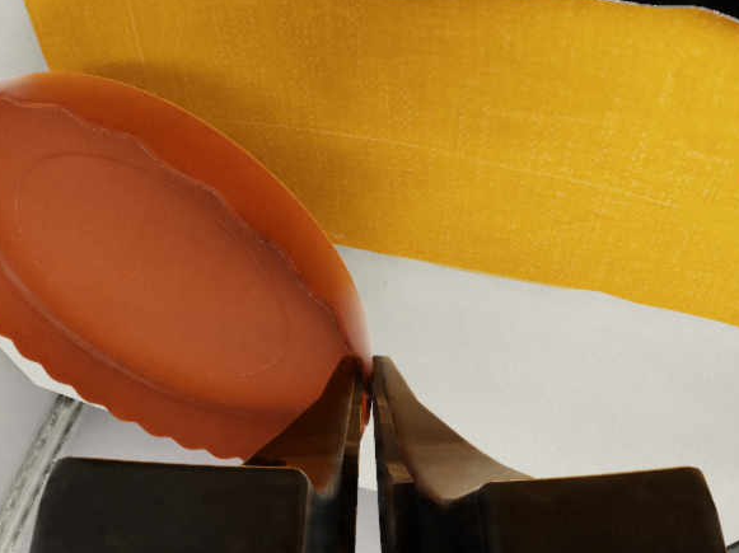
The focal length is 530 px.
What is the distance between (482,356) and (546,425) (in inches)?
2.67

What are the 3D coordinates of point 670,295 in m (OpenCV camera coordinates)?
(0.110, 0.004, 0.174)

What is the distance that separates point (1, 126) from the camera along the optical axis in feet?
0.420

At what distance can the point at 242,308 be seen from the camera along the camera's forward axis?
6.35 inches

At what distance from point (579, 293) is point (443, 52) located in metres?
0.104

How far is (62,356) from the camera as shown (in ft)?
0.703

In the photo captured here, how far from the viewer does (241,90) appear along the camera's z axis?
0.528ft

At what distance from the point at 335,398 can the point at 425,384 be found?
169mm

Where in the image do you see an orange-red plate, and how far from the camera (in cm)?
[57,228], 15.8 cm

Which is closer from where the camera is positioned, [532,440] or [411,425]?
[411,425]

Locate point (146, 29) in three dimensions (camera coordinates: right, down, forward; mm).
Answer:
(-70, -81, 149)

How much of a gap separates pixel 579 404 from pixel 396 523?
206 millimetres

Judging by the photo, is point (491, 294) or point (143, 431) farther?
point (143, 431)

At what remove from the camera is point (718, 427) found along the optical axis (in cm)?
22.4

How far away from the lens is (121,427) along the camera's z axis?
22.04 inches

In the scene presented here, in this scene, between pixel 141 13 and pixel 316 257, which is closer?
pixel 316 257

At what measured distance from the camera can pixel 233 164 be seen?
104 mm

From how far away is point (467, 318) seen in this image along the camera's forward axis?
221 millimetres
